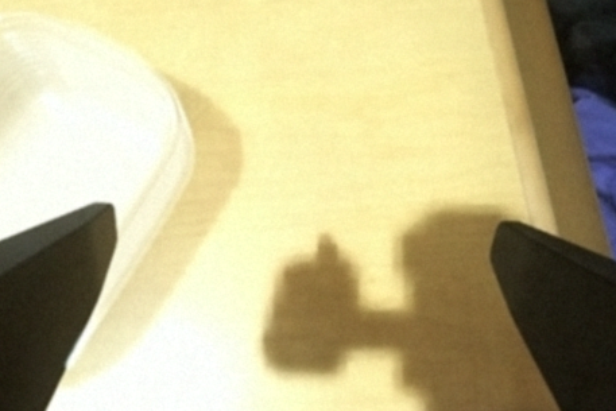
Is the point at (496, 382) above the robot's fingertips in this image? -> no
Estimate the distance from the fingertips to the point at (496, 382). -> 26.1 centimetres
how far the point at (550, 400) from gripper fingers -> 28.0 centimetres
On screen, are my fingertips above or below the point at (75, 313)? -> above
